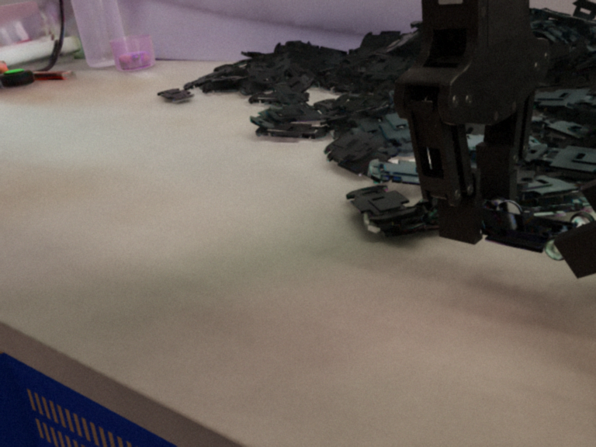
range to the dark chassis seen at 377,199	0.37 m.
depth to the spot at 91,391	0.28 m.
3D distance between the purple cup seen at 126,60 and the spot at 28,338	0.75 m.
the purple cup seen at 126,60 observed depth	0.97 m.
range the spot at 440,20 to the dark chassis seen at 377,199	0.14 m.
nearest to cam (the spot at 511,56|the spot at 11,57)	The spot at 511,56.
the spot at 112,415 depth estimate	0.75 m.
